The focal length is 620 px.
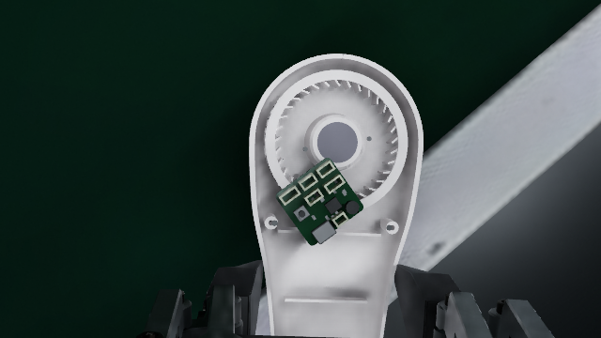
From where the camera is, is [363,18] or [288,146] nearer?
[288,146]

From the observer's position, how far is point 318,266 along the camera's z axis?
237mm

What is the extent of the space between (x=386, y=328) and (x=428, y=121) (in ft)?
0.305

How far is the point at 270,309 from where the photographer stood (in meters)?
0.221

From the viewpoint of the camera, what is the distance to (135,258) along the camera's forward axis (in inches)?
10.68

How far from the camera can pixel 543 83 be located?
0.276 m

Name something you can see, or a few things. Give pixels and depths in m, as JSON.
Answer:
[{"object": "green circuit module", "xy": [315, 200], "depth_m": 0.217}]

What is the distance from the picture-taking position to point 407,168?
0.235 m

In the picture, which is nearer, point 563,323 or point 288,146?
point 288,146

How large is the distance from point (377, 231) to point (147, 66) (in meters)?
0.125

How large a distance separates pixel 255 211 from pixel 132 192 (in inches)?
3.07

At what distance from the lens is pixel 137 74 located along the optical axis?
0.899 feet

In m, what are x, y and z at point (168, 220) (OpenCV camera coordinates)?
(-0.058, 0.022, 0.272)

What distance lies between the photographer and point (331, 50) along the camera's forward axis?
27.6 cm

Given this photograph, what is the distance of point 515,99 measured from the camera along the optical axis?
275 mm

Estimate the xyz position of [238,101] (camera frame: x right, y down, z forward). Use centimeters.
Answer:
(-2.8, -3.0, 27.4)

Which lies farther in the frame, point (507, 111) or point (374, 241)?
point (507, 111)

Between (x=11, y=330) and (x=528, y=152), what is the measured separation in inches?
9.42
